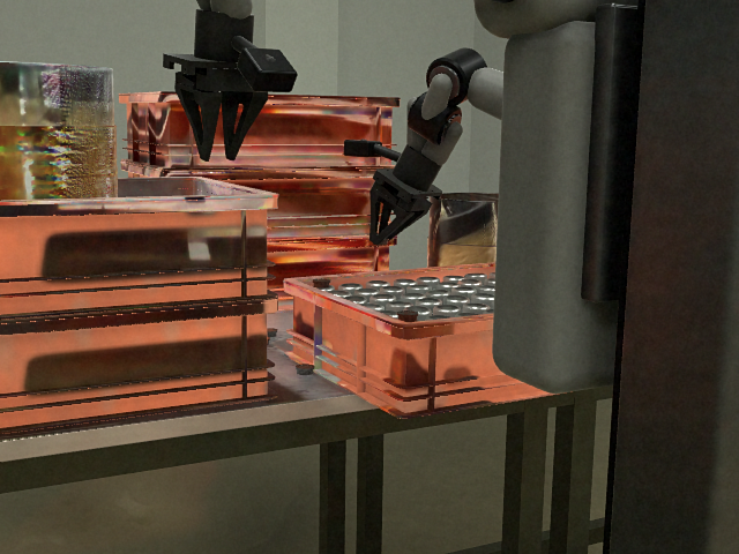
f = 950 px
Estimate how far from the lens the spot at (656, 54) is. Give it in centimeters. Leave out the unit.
65.7
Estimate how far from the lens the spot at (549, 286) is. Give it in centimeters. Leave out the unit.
72.9
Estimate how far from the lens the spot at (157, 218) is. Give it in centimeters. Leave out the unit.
98.6
